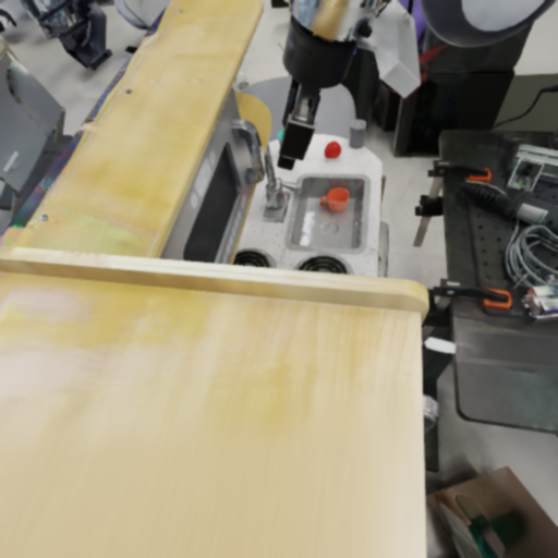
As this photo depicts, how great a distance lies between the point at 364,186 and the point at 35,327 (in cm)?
79.6

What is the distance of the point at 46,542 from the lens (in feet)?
0.664

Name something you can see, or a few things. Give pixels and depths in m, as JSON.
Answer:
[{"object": "microwave door", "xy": [223, 171], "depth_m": 0.505}, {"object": "larger gray cylinder", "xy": [356, 129], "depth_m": 0.946}, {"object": "red cup", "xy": [339, 195], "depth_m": 0.980}, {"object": "coiled grey cable", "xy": [532, 228], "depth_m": 0.566}]

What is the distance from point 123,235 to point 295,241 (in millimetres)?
587

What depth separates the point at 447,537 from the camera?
97.1 centimetres

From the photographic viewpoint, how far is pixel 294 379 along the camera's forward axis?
0.770 ft

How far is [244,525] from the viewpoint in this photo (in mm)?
197

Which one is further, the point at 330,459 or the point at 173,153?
the point at 173,153

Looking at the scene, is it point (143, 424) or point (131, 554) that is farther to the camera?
point (143, 424)

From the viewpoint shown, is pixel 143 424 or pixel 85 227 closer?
pixel 143 424

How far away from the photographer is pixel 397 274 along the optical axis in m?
1.418

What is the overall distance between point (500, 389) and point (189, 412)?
44.7 centimetres

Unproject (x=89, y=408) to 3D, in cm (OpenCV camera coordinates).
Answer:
(-12.2, 8.4, 24.0)

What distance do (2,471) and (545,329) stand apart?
0.632 meters

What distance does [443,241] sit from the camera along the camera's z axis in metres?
1.472

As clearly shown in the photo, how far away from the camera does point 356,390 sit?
0.227 m

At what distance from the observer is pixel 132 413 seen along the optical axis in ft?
0.770

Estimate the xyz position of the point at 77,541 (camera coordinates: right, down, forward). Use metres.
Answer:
(-0.109, 0.142, 0.201)
